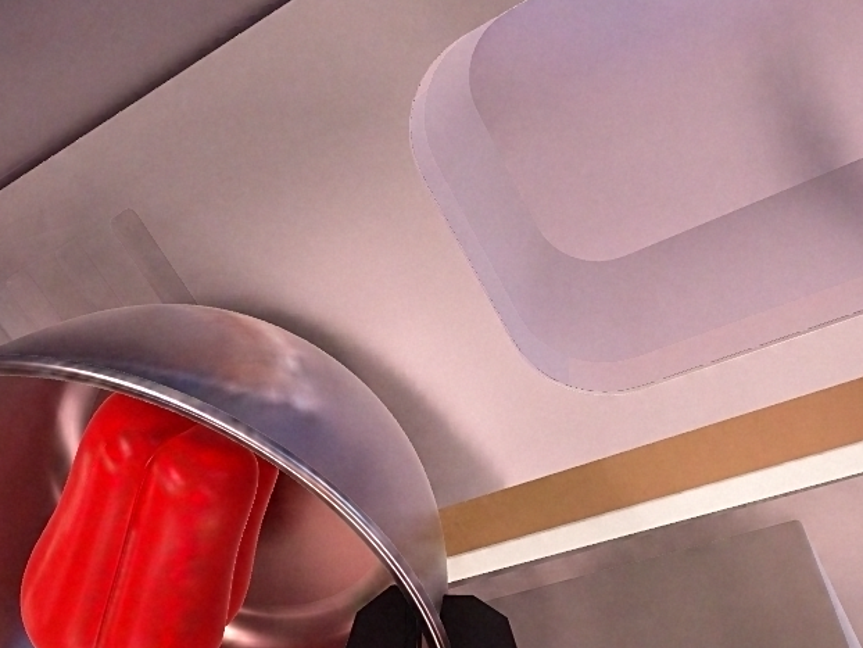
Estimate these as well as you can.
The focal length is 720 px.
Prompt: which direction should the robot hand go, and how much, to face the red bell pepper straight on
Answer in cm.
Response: Left by 5.1 centimeters / up by 2.4 centimeters

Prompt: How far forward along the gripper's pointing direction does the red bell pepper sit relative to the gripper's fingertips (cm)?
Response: Roughly 0.8 centimeters

